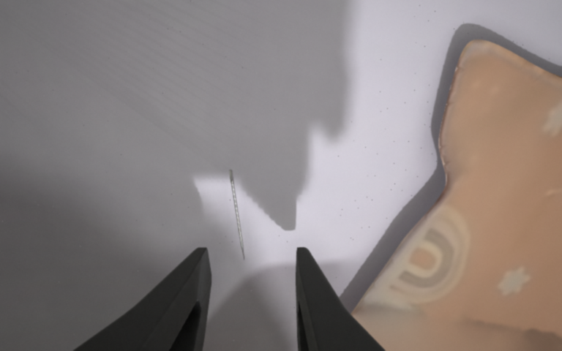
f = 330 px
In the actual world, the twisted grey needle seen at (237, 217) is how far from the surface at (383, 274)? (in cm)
5.3 cm
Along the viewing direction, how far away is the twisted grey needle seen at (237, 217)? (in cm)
10.8 cm
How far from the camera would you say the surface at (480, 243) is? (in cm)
10.6 cm
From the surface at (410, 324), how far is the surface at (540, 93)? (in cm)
8.6 cm
